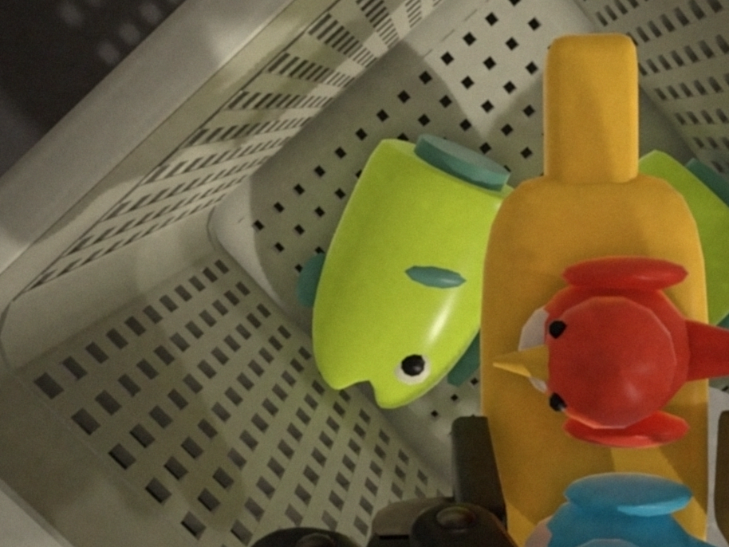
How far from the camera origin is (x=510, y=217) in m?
0.162

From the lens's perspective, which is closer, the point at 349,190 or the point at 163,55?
the point at 163,55

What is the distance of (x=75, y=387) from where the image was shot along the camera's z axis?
19.4 centimetres

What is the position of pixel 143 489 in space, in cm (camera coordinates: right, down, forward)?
(-4.4, 4.3, 19.0)

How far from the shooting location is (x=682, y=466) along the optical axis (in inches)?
6.24

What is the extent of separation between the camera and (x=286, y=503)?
227mm

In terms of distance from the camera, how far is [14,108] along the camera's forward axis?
28.7 cm

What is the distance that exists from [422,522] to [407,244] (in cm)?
13.7

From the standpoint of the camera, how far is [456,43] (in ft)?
0.895

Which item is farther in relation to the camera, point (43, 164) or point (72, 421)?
point (72, 421)

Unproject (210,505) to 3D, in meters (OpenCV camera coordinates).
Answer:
(-0.034, 0.051, 0.208)

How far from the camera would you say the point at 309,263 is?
27.2 cm

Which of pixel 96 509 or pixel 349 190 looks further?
pixel 349 190

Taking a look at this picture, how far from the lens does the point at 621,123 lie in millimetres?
161

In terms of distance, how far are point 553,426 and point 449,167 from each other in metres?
0.105

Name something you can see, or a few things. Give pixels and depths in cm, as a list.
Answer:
- yellow-green fish toy [401, 219]: 25.0 cm

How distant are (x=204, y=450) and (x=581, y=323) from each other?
0.116 m

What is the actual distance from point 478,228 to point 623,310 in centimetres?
12.5
